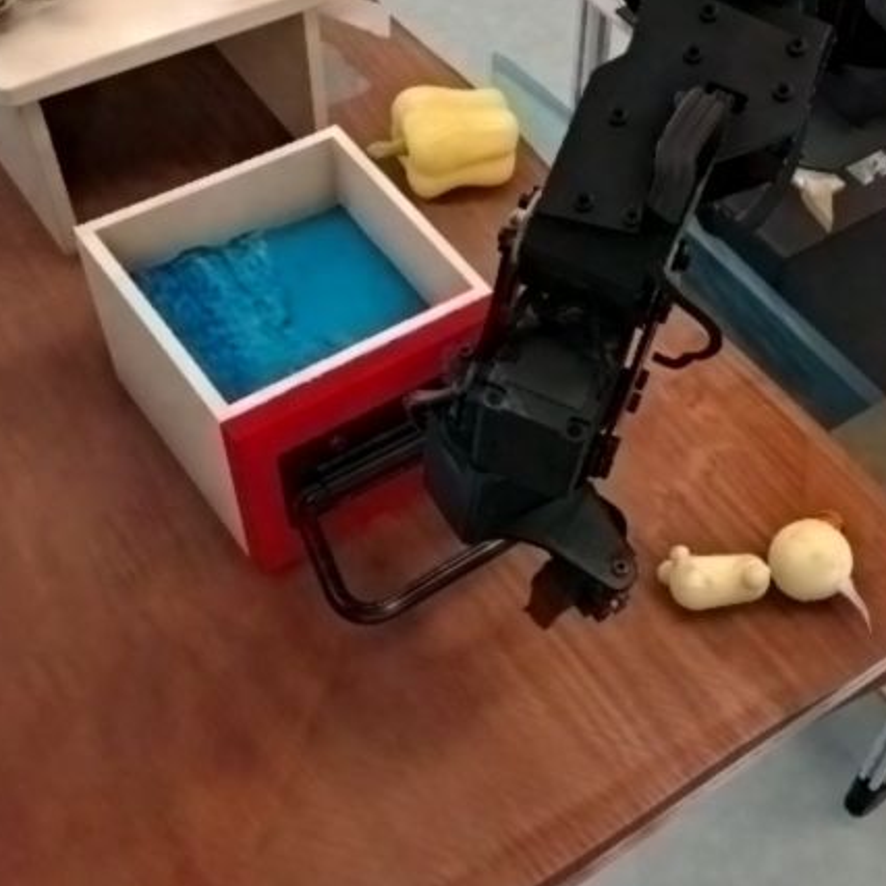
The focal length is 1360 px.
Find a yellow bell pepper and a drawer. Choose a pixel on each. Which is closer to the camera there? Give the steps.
Yellow bell pepper: pixel (426, 127), depth ≈ 63.3 cm
Drawer: pixel (262, 488), depth ≈ 49.2 cm
Comparison: 49.2 < 63.3
Closer: drawer
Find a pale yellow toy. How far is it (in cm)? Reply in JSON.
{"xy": [816, 561], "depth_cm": 52.9}
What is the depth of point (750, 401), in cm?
60.8
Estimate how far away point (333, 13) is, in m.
0.740
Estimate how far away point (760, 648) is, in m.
0.535
